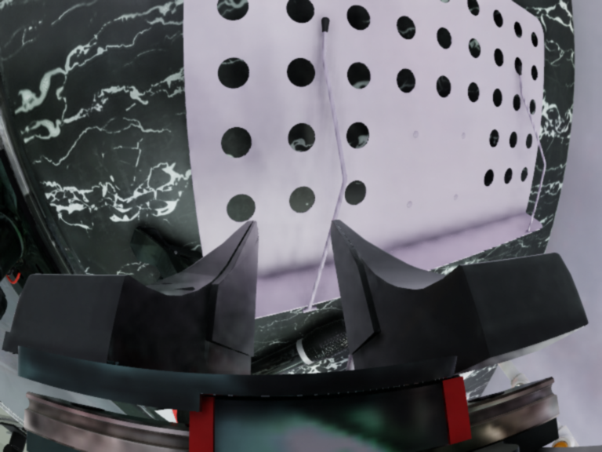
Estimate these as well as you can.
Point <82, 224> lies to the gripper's left.
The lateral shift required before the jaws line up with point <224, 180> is 4.3cm left.
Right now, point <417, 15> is 19.1cm from the gripper tips.
